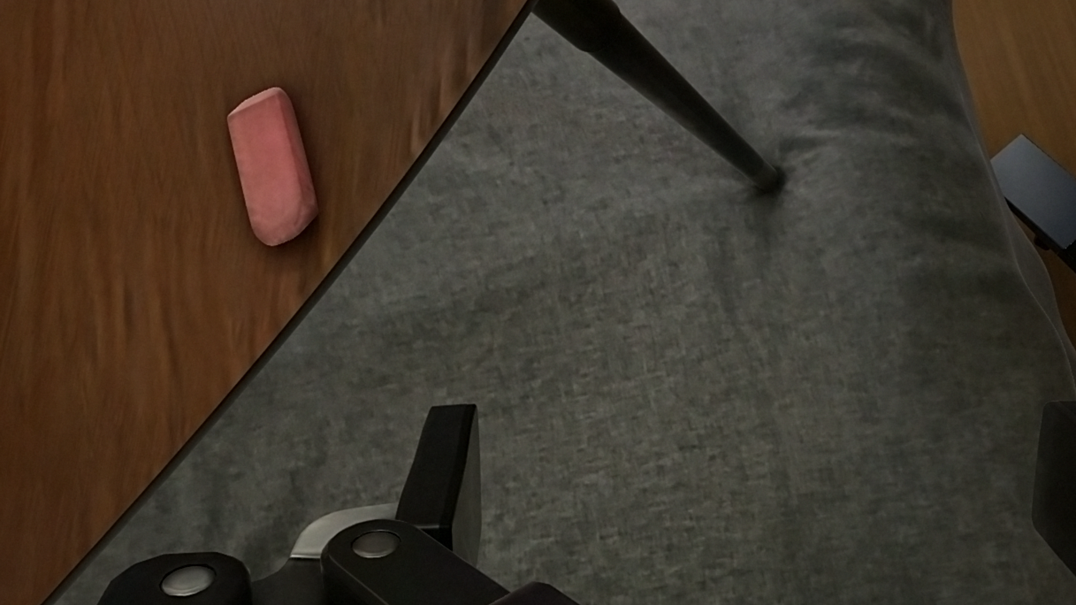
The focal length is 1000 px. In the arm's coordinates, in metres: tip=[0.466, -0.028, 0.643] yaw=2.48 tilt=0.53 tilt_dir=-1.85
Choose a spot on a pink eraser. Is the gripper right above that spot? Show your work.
Pink eraser: at (259, 154)
Going straight down, the gripper lands at: (779, 479)
Error right in the picture ≈ -0.159 m
Error up in the picture ≈ 0.102 m
Picture right, in the arm's axes = (cos(yaw), sin(yaw)) = (cos(2.48), sin(2.48)) = (-0.789, 0.614)
Picture up, in the arm's axes = (-sin(yaw), cos(yaw)) = (-0.614, -0.789)
Move = error right · picture right + error up · picture up = -0.159 · (-0.789, 0.614) + 0.102 · (-0.614, -0.789) = (0.063, -0.178) m
Target = tip + move = (0.466, -0.028) + (0.063, -0.178) = (0.529, -0.206) m
Length of the move = √(0.063² + (-0.178)²) = 0.189 m
Lined up (within 0.02 m)? 0.189 ≥ 0.02, so no
